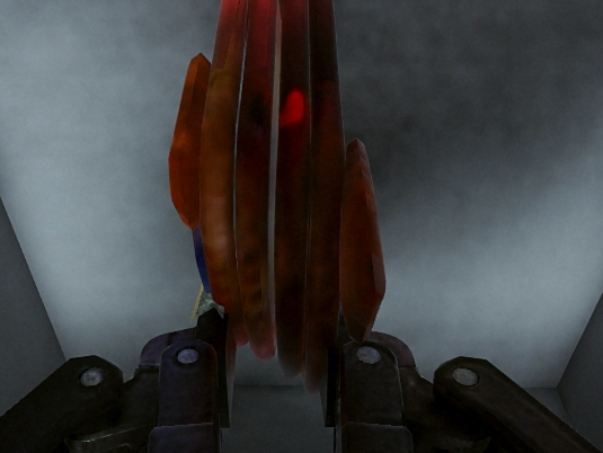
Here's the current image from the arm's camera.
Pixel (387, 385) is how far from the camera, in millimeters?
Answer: 119 millimeters
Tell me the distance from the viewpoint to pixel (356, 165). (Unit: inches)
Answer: 4.6 inches
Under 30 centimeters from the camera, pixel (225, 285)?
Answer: Yes
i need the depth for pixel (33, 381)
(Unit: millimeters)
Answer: 351 millimeters
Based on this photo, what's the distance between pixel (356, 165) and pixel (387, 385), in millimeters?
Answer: 43 millimeters
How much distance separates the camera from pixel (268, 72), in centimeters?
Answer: 12.8 centimeters
